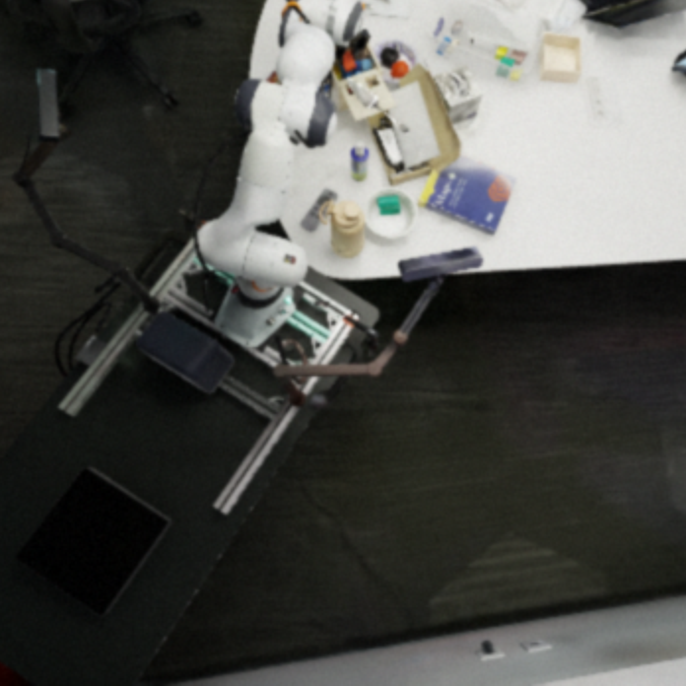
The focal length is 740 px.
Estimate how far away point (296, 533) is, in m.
2.610
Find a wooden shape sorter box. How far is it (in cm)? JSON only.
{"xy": [347, 97], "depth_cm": 209.2}
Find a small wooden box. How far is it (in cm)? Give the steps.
Position in the image: (568, 56)
Endpoints: (559, 34), (559, 82)
Size in the image = 82 - 34 = 48 px
Physical size ≈ 15.8 cm
Distance from the camera = focal length * physical size / size in the image = 740 * 15.8 / 48 = 243.6 cm
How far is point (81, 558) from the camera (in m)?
1.748
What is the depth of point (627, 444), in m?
2.855
